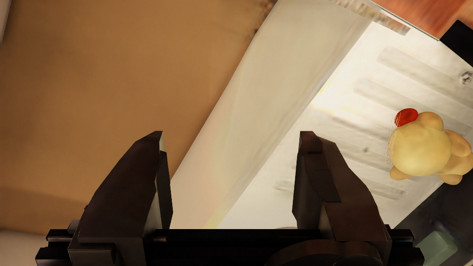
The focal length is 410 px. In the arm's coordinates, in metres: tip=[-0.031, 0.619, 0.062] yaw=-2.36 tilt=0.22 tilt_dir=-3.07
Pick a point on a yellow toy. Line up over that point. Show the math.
Yellow toy: pixel (430, 142)
Going straight down, the gripper lands at: (194, 1)
Offset right in the image: about 0.101 m
Offset up in the image: about -0.027 m
Image right, in the arm's axes = (cos(yaw), sin(yaw)) = (cos(-2.36), sin(-2.36)) = (-0.710, -0.704)
Image up, in the arm's axes = (-sin(yaw), cos(yaw)) = (0.704, -0.710)
Move = offset right * image right + offset up * image up = 0.101 * (-0.710, -0.704) + (-0.027) * (0.704, -0.710) = (-0.091, -0.052) m
Target = tip + move = (-0.031, 0.619) + (-0.091, -0.052) = (-0.122, 0.567) m
Length of the move = sqrt((-0.091)^2 + (-0.052)^2) = 0.105 m
Already lined up (within 0.02 m)? 0.105 >= 0.02, so no
